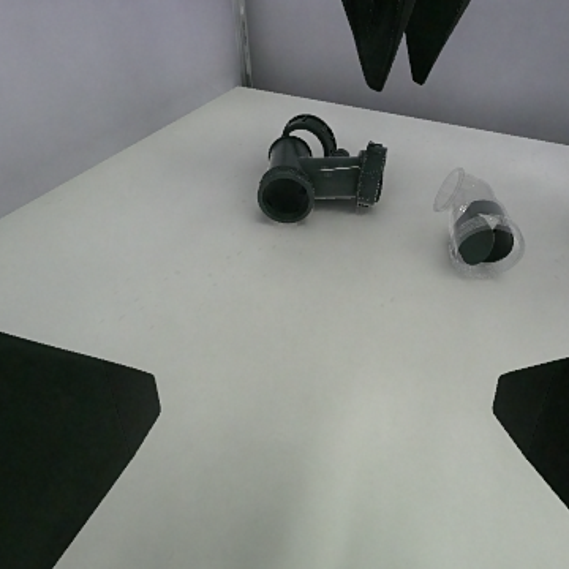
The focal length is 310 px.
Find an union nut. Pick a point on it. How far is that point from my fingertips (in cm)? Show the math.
Where the fingertips would meet: pixel (326, 355), depth ~ 7.6 cm
Union nut: pixel (376, 157), depth ~ 31.2 cm
Forward = object depth - fingertip depth = 31.2 - 7.6 = 23.6 cm
Right of the fingertips ~ 6.1 cm
Down from the fingertips ~ -14.5 cm
Straight-line distance = sqrt(forward**2 + right**2 + down**2) = sqrt(23.6**2 + 6.1**2 + (-14.5)**2) = 28.4 cm
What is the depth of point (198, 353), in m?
0.230
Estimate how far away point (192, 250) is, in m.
0.303
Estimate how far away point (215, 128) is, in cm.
48.5
